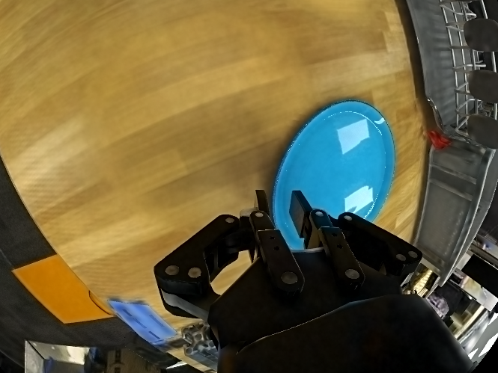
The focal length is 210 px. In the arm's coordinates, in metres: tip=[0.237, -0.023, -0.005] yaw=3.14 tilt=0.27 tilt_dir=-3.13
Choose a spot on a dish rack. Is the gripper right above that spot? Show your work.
Dish rack: pixel (443, 55)
Going straight down, the gripper lands at: (267, 191)
Gap right in the picture ≈ 0.297 m
Gap up in the picture ≈ 0.196 m
Picture right, in the arm's axes = (cos(yaw), sin(yaw)) = (cos(3.14), sin(3.14)) = (-1.000, 0.002)
Picture up, in the arm's axes = (-sin(yaw), cos(yaw)) = (-0.002, -1.000)
Move = gap right · picture right + gap up · picture up = 0.297 · (-1.000, 0.002) + 0.196 · (-0.002, -1.000) = (-0.297, -0.195) m
New position = tip + move = (0.237, -0.023) + (-0.297, -0.195) = (-0.060, -0.218) m
Distance to move = √((-0.297)² + (-0.195)²) = 0.355 m
Lined up (within 0.02 m)? 0.355 ≥ 0.02, so no
